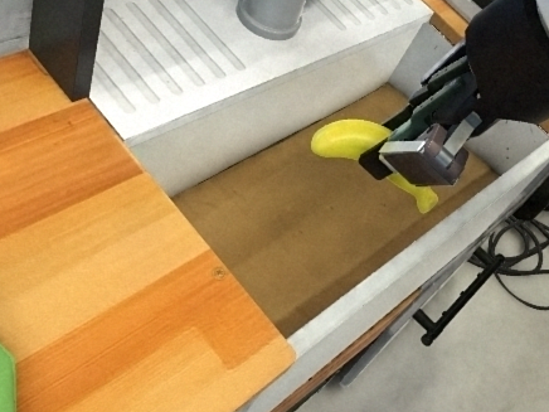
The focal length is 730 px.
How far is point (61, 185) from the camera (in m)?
0.40
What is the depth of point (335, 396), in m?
1.00
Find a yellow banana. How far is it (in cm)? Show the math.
Location: (350, 131)
Edges: (351, 119), (351, 158)
Size in pixels = 158 - 119 = 39 px
Real size: about 2.7 cm
Depth = focal length * real size / size in pixels = 730 * 2.7 / 39 = 50.5 cm
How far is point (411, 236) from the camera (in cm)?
57.5
